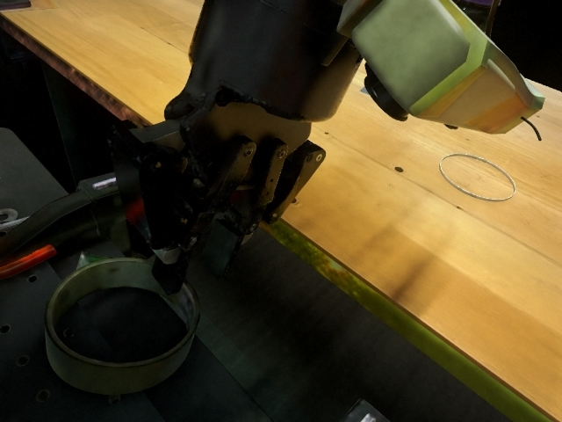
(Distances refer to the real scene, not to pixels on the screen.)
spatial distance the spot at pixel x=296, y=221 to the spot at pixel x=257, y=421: 15.2 cm
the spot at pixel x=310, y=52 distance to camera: 14.9 cm
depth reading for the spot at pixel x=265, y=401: 104.0 cm
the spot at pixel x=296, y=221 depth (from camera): 31.8 cm
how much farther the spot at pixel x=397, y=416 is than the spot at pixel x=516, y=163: 61.7 cm
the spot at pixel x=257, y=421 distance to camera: 21.5 cm
